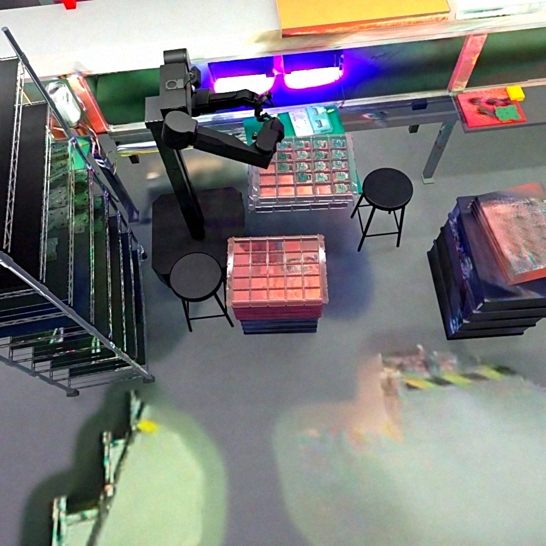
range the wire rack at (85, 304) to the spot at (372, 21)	189 cm
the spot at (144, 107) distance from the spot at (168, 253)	87 cm
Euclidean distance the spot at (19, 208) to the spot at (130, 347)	108 cm
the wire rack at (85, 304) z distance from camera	199 cm
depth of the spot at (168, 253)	293 cm
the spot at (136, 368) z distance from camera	250 cm
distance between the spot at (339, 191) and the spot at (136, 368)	143 cm
